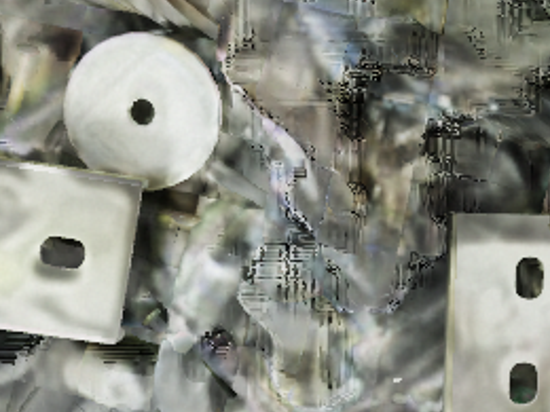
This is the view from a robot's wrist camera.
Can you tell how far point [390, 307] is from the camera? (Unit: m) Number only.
0.155
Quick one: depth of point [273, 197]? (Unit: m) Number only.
0.162
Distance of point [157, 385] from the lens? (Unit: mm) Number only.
159
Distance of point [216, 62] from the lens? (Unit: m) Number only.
0.157
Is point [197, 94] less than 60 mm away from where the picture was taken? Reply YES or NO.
NO
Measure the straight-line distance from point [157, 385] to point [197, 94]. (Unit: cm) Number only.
3.8
